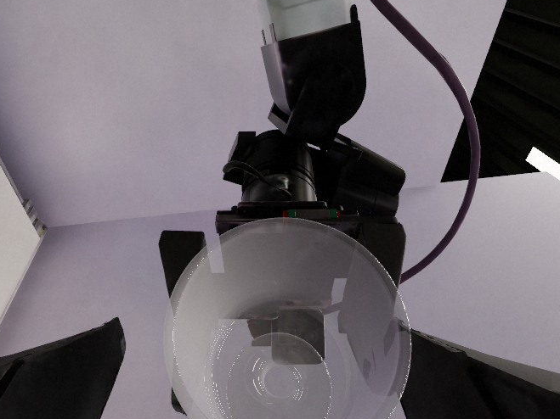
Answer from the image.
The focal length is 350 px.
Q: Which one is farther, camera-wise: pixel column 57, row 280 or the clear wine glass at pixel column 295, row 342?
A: Pixel column 57, row 280
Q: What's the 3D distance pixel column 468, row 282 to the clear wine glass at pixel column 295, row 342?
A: 60.5 centimetres
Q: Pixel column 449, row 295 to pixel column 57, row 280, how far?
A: 71.7 centimetres
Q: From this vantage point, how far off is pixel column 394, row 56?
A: 67.6 centimetres
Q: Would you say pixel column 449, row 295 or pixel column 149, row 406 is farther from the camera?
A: Pixel column 449, row 295
